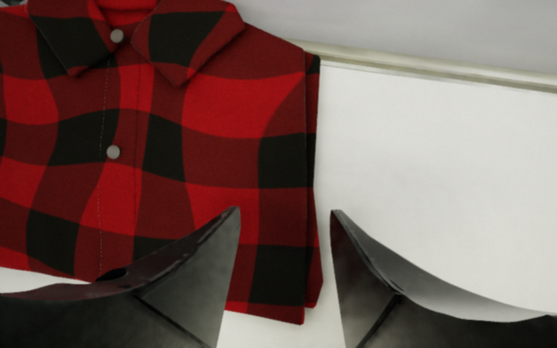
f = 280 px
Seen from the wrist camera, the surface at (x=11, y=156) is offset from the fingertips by 21 cm to the left.
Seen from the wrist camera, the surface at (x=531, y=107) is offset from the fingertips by 17 cm to the right.
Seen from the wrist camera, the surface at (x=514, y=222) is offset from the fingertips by 16 cm to the right.
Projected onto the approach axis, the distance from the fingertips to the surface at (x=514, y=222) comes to 3 cm.
